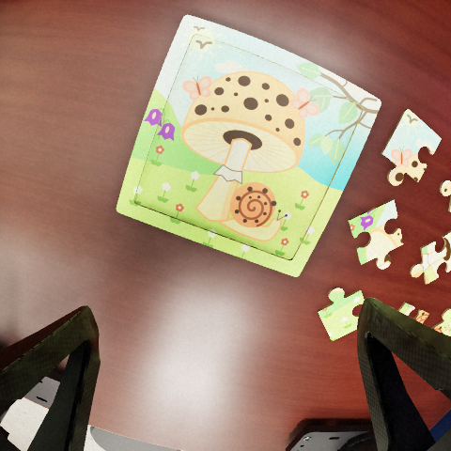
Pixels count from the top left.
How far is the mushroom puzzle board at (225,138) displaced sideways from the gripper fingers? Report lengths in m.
0.002 m to the right
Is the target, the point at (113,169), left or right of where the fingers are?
Left
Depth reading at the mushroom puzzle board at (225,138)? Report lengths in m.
0.191 m
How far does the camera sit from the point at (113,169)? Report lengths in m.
0.202 m
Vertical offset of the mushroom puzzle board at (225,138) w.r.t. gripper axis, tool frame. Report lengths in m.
0.038 m up
